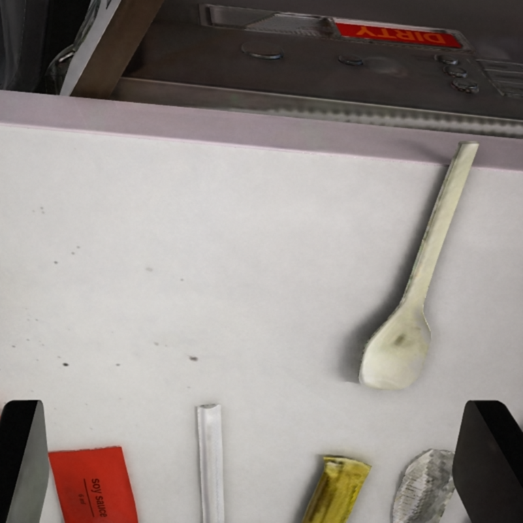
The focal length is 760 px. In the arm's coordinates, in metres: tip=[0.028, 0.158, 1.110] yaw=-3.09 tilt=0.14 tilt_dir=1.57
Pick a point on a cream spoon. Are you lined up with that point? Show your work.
Cream spoon: at (393, 355)
Where the gripper would land: above the picture
Gap right in the picture ≈ 0.105 m
Gap up in the picture ≈ -0.160 m
Picture right, in the arm's axes = (cos(yaw), sin(yaw)) = (cos(-3.09), sin(-3.09)) = (-0.999, -0.052)
Picture up, in the arm's axes = (-sin(yaw), cos(yaw)) = (0.052, -0.999)
Move = gap right × picture right + gap up × picture up = 0.105 × (-0.999, -0.052) + (-0.160) × (0.052, -0.999) = (-0.113, 0.154) m
Target = tip + move = (0.028, 0.158) + (-0.113, 0.154) = (-0.085, 0.312) m
Length of the move = √((-0.113)² + 0.154²) = 0.191 m
Lined up (within 0.02 m)? 0.191 ≥ 0.02, so no
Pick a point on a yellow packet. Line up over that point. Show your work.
Yellow packet: at (349, 479)
Where the gripper would land: above the picture
Gap right in the picture ≈ 0.093 m
Gap up in the picture ≈ -0.257 m
Picture right, in the arm's axes = (cos(yaw), sin(yaw)) = (cos(-3.09), sin(-3.09)) = (-0.999, -0.052)
Picture up, in the arm's axes = (-sin(yaw), cos(yaw)) = (0.052, -0.999)
Move = gap right × picture right + gap up × picture up = 0.093 × (-0.999, -0.052) + (-0.257) × (0.052, -0.999) = (-0.106, 0.252) m
Target = tip + move = (0.028, 0.158) + (-0.106, 0.252) = (-0.078, 0.410) m
Length of the move = √((-0.106)² + 0.252²) = 0.273 m
Lined up before moving (within 0.02 m)? 0.273 ≥ 0.02, so no
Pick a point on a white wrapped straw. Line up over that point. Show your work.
White wrapped straw: at (212, 453)
Where the gripper would land: above the picture
Gap right in the picture ≈ 0.007 m
Gap up in the picture ≈ -0.236 m
Picture right, in the arm's axes = (cos(yaw), sin(yaw)) = (cos(-3.09), sin(-3.09)) = (-0.999, -0.052)
Picture up, in the arm's axes = (-sin(yaw), cos(yaw)) = (0.052, -0.999)
Move = gap right × picture right + gap up × picture up = 0.007 × (-0.999, -0.052) + (-0.236) × (0.052, -0.999) = (-0.019, 0.235) m
Target = tip + move = (0.028, 0.158) + (-0.019, 0.235) = (0.009, 0.393) m
Length of the move = √((-0.019)² + 0.235²) = 0.236 m
Lined up before moving (within 0.02 m)? 0.236 ≥ 0.02, so no
